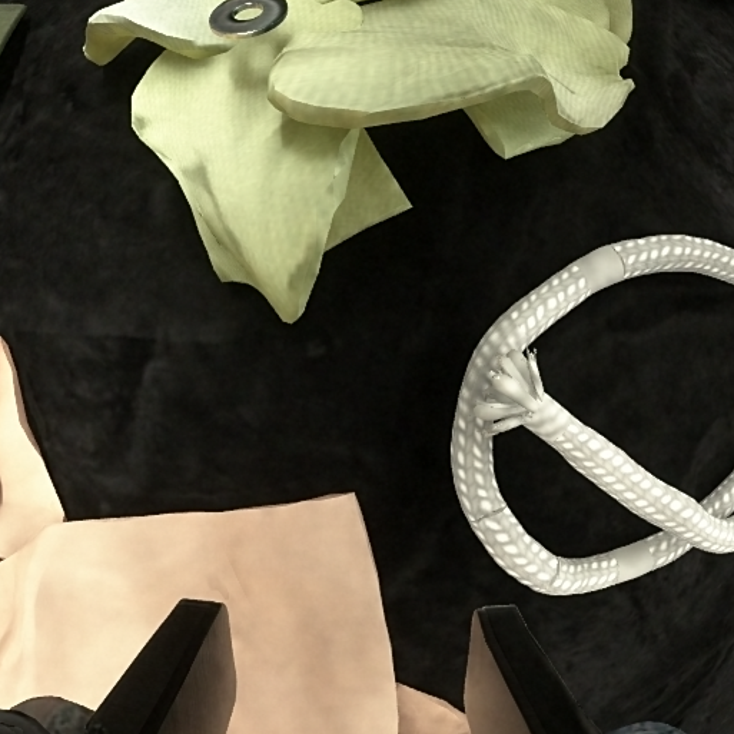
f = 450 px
please estimate depth for the surface at 568,491
Use metres. Round it. Leave out the unit.
0.15
Out of the surface at 686,563 and the washer at pixel 238,29, which is closer in?
washer at pixel 238,29
Please report the distance between the lens and the surface at 221,571. Use metres. Round it. Leave out the unit.
0.14
Compute the depth of the surface at 57,160 in camera coordinates. Use metres. Round it. Leave out the unit.
0.15
is the camera less than 0.4 meters away from the surface at 372,243
yes
If I'm looking through this camera, how far away is the surface at 391,40 in metres? Round it. Leave out the unit.
0.10
